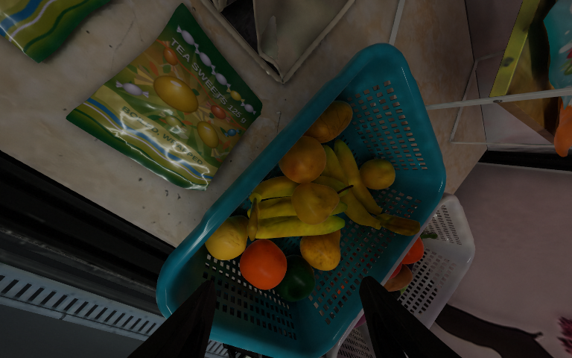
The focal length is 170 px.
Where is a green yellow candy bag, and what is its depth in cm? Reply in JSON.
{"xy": [187, 100], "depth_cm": 19.0}
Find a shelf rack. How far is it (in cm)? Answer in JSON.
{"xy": [520, 84], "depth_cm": 19.0}
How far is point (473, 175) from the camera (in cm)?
59.2
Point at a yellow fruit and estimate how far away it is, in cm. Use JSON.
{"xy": [304, 200], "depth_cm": 21.3}
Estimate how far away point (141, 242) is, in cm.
23.0
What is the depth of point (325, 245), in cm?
27.3
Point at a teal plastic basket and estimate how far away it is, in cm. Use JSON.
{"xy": [260, 338], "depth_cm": 19.9}
